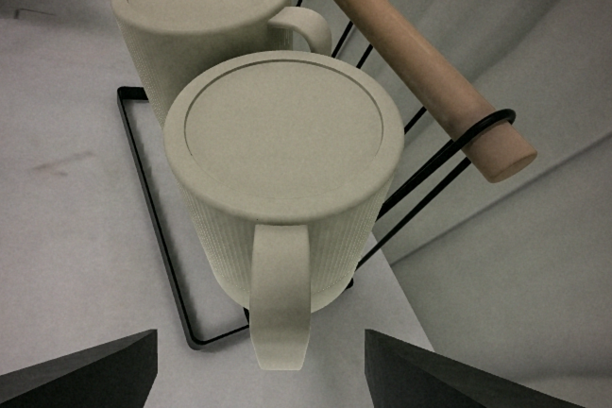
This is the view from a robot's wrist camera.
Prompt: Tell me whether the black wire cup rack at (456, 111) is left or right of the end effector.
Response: Right.

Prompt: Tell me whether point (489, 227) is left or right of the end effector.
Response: Right.

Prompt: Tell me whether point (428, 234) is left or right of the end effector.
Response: Right.

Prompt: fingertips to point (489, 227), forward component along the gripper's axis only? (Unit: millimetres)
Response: Approximately 150 millimetres.

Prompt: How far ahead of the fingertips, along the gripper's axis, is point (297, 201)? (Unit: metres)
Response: Approximately 0.018 metres.

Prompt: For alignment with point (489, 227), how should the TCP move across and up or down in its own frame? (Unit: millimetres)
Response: Right: 148 millimetres, then up: 15 millimetres.

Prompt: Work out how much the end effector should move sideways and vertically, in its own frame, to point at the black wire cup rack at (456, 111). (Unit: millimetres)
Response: Right: 59 millimetres, then up: 63 millimetres.

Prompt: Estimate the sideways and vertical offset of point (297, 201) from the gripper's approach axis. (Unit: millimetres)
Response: Right: 9 millimetres, then up: 35 millimetres.

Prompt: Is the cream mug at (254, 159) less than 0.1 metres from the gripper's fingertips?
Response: Yes.

